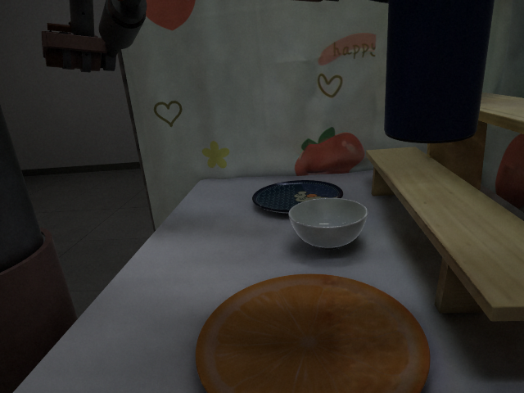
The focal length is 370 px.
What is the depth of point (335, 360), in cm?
32.3
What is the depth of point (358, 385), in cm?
29.6
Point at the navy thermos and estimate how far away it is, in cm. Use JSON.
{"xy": [444, 53], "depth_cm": 23.1}
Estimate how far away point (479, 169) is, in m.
0.67
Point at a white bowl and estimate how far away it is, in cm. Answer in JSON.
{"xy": [317, 228], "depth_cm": 48.1}
